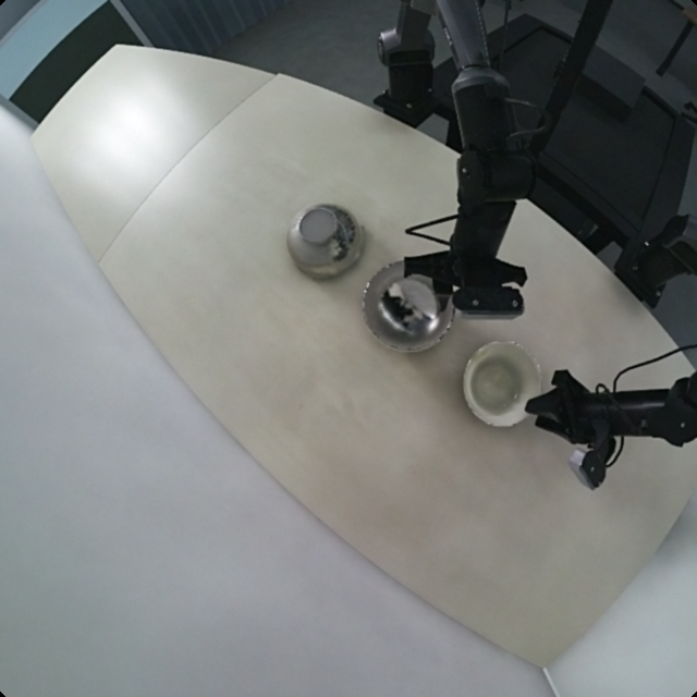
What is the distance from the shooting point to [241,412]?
1.864ft

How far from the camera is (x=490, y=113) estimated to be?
0.227 m

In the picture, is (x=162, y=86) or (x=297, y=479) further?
(x=162, y=86)

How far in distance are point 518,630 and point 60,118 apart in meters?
2.416

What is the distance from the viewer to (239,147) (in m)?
0.658

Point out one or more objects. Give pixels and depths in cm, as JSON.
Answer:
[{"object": "pale bowl", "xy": [496, 376], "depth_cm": 51.0}]

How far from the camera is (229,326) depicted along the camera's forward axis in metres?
0.594

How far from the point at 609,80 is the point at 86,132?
1714mm

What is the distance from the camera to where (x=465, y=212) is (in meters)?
0.307

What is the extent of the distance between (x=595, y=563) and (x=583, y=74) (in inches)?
44.06

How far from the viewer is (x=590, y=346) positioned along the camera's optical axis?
1.623 feet

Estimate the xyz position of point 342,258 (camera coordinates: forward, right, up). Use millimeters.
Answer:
(541, -10, 148)

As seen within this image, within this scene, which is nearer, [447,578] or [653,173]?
[447,578]

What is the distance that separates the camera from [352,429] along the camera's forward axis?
1.763 ft

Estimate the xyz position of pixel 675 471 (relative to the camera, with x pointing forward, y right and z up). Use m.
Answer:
(0.425, 0.674, -0.252)

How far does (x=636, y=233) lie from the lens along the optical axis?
48.5 centimetres

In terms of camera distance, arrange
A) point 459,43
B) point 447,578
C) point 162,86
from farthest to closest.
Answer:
1. point 162,86
2. point 447,578
3. point 459,43

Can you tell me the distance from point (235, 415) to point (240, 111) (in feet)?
2.411
